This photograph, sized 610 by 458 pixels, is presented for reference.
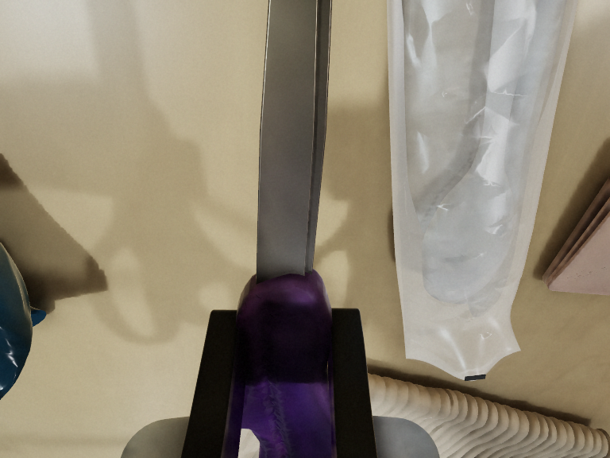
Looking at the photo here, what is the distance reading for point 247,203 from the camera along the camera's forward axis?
0.165 metres

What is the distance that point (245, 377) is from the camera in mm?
112

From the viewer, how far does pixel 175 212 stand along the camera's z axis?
0.550 ft

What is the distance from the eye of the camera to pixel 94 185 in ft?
0.524

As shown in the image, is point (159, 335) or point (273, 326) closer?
point (273, 326)

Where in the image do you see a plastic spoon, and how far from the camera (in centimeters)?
(476, 219), 14.7 centimeters

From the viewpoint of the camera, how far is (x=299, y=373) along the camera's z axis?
11.0 cm

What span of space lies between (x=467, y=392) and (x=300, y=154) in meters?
0.217

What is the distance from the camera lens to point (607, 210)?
15.9cm

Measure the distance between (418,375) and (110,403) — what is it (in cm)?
16.8

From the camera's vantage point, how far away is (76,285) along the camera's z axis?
190mm

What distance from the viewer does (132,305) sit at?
0.653 ft

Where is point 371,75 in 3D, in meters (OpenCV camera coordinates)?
(0.020, -0.047, 0.137)

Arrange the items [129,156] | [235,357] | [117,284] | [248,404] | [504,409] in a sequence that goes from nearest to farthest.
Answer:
[235,357], [248,404], [129,156], [117,284], [504,409]

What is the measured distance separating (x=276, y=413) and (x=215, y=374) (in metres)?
0.039

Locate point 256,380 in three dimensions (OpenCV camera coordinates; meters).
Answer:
(-0.012, 0.038, 0.112)

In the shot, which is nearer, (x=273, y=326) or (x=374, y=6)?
(x=273, y=326)
